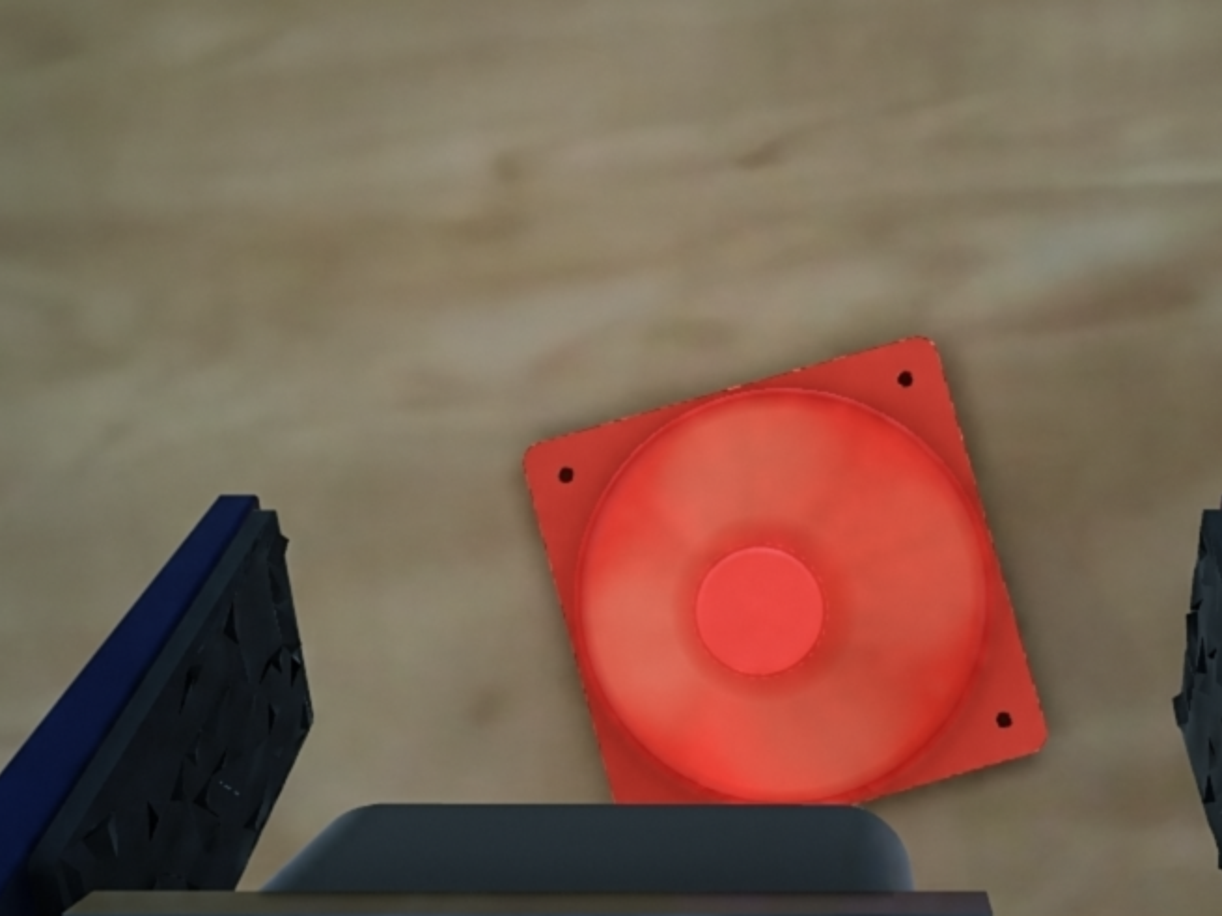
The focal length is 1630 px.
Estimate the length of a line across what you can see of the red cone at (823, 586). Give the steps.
True size ≈ 12.8 cm
Edge pixels: (574, 657), (992, 539)
Size in the image = √((992 - 574)² + (657 - 539)²) = 434 px
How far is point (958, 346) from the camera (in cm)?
49.4
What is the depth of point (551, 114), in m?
0.499
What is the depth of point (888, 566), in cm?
37.1
